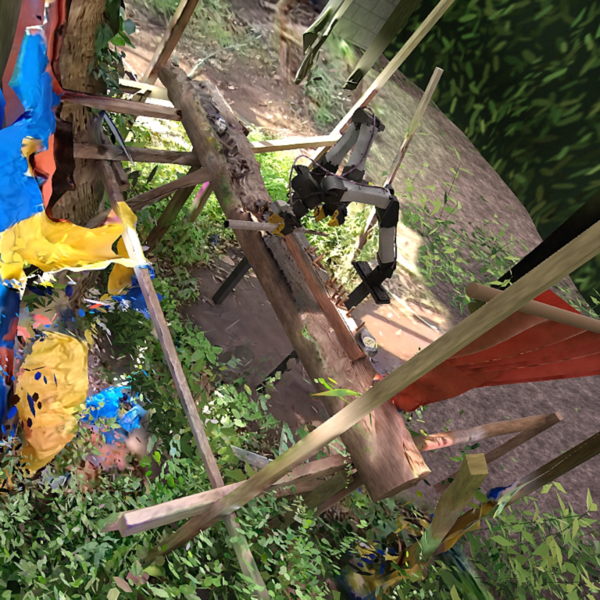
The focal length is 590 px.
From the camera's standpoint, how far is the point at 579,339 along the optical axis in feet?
4.502

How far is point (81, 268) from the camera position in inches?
80.01

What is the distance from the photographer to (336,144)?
2.463m

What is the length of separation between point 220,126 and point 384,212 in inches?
34.54

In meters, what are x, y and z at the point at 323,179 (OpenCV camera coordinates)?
(0.080, -0.404, 1.958)

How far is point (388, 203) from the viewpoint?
2015 millimetres

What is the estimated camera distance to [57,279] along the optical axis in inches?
93.47

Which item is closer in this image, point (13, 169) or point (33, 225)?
point (13, 169)

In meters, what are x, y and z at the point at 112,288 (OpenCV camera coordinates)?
(-0.720, -0.044, 2.254)

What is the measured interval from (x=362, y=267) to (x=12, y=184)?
51.56 inches

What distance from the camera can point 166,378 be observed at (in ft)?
7.824

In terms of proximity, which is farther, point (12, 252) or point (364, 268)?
point (364, 268)

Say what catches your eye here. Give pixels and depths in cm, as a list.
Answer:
- long grey pipe [231, 224]: 182.6 cm
- long pegged rack [312, 276]: 210.3 cm

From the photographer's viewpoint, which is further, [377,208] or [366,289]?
[366,289]

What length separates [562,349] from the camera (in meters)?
1.403

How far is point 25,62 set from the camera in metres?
1.710

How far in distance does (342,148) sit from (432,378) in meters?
1.168

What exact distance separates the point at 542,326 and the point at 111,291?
1.596 meters
